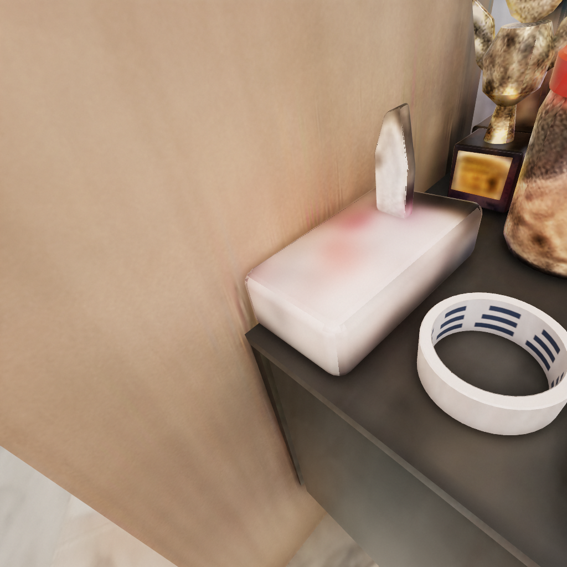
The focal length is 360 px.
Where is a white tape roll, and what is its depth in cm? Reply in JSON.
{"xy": [444, 391], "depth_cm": 22.3}
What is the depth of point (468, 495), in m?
0.20
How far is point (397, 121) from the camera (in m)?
0.27
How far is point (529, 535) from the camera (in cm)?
18.3
